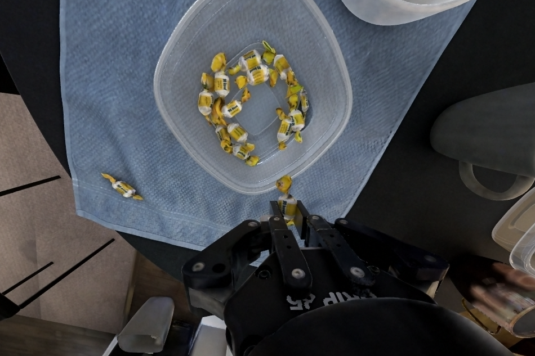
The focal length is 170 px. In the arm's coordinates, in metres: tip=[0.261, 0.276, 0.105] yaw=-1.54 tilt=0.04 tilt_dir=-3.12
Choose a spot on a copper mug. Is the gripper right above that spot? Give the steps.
Copper mug: at (511, 298)
Where the gripper would land: (275, 183)
Gap right in the image ≈ 0.349 m
Gap up in the image ≈ -0.156 m
Image right, in the arm's axes = (cos(yaw), sin(yaw)) = (cos(-1.54), sin(-1.54)) = (0.031, -1.000)
Image up, in the arm's axes = (-sin(yaw), cos(yaw)) = (1.000, 0.031)
Move = gap right * image right + gap up * image up = 0.349 * (0.031, -1.000) + (-0.156) * (1.000, 0.031) = (-0.145, -0.354) m
Target = tip + move = (0.261, 0.276) + (-0.145, -0.354) = (0.116, -0.078) m
Length of the move = sqrt((-0.145)^2 + (-0.354)^2) = 0.383 m
Lined up (within 0.02 m)? 0.383 >= 0.02, so no
